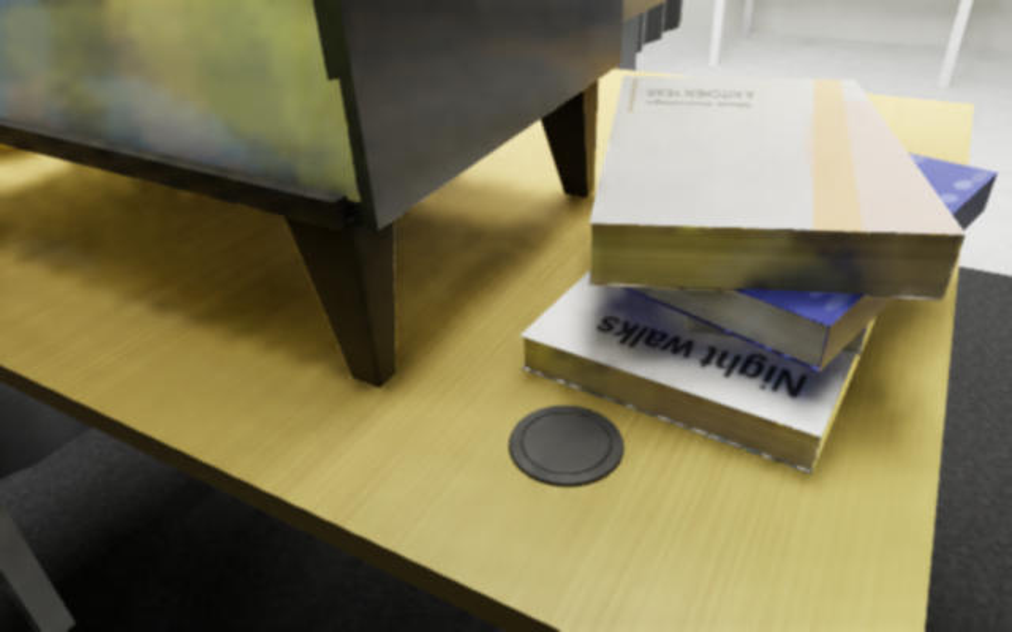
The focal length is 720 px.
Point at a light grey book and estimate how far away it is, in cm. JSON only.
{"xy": [767, 161], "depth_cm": 36.2}
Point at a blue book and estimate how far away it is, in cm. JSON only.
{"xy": [788, 334], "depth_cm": 31.2}
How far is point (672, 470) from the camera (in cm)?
32.1
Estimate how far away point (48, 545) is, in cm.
122.5
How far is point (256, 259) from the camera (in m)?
0.503
